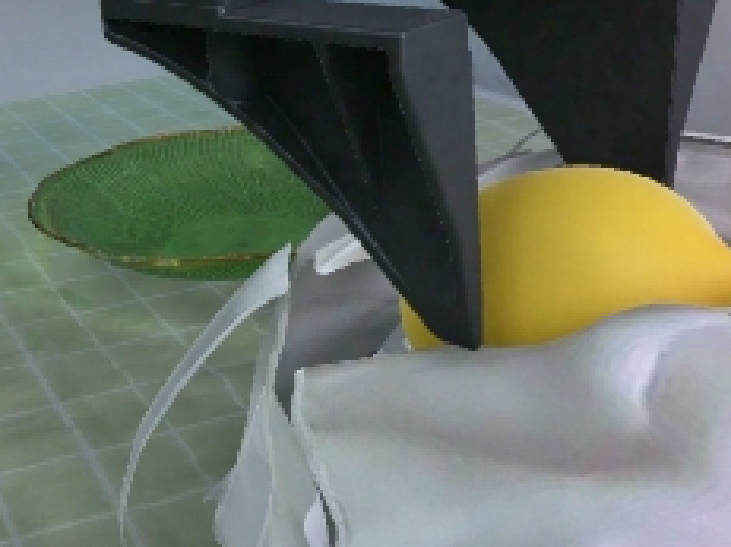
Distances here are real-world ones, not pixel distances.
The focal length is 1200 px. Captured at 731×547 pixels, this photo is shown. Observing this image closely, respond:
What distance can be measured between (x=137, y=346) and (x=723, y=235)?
282 millimetres

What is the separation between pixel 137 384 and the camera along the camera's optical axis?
1.704 feet

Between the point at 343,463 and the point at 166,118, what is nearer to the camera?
the point at 343,463

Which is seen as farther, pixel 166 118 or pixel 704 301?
pixel 166 118

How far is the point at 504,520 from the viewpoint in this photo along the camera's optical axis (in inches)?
10.22

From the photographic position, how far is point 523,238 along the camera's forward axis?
0.929 feet

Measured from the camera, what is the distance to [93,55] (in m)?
1.21

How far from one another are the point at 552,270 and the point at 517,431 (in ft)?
0.12

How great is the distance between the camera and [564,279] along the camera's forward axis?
0.28 meters

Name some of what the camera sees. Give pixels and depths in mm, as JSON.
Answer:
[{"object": "yellow lemon", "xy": [552, 286], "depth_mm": 277}]

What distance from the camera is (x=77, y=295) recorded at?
0.61 meters

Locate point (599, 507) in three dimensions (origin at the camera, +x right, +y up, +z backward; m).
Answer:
(0.046, -0.047, -0.257)

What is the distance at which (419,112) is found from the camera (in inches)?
9.71

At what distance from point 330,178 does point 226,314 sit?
0.205 feet

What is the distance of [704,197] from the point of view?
0.37 metres

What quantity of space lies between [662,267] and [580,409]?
0.04m

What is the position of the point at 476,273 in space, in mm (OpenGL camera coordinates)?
(23, 0, -275)
